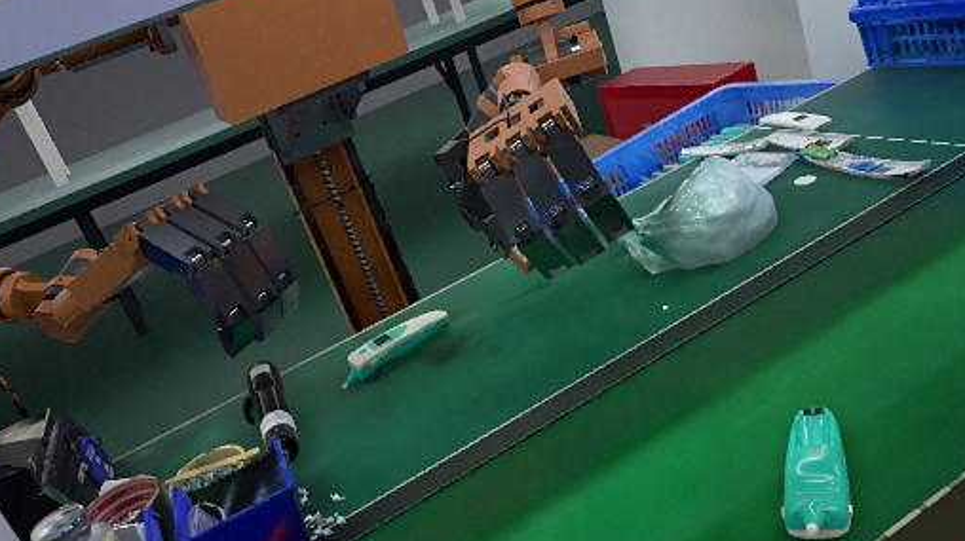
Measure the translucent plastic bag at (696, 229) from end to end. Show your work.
Real span ≈ 16.3 cm
Endpoints: (647, 269), (754, 182)
Apparent span = √((754 − 647)² + (269 − 182)²) = 138 px
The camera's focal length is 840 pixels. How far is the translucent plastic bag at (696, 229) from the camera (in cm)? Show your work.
Distance from the camera = focal length × real span / apparent span = 840 × 16.3 / 138 = 99.2 cm
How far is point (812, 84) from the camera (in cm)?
164.5
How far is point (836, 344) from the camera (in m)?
0.742
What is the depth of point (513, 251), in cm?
92.9
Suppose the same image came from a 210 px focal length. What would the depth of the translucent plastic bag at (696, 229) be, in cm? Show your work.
Distance from the camera = focal length × real span / apparent span = 210 × 16.3 / 138 = 24.8 cm
